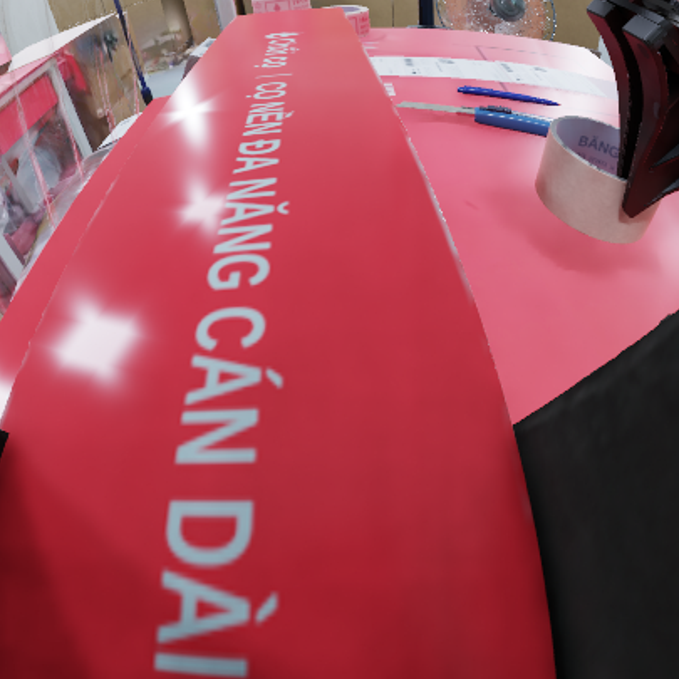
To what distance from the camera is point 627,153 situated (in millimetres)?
211

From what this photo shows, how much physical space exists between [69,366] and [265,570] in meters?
0.048

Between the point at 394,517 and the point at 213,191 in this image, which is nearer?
the point at 394,517

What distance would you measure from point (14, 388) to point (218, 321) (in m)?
0.038

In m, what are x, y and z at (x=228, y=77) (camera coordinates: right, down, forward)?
(-0.042, -0.108, 0.163)

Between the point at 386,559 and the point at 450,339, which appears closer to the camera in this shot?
the point at 386,559

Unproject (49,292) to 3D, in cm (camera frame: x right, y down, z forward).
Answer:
(-15.0, -2.9, 20.5)

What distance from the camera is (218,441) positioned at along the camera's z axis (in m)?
0.058

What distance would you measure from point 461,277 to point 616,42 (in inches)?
7.89

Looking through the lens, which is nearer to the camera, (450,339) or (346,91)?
(450,339)

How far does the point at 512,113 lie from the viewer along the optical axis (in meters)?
0.437

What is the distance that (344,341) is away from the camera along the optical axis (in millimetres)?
69

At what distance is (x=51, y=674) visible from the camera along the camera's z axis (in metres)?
0.036

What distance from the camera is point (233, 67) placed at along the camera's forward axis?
0.570ft

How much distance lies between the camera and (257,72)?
0.165 metres

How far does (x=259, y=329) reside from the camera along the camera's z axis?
0.232ft

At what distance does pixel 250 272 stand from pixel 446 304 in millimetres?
34
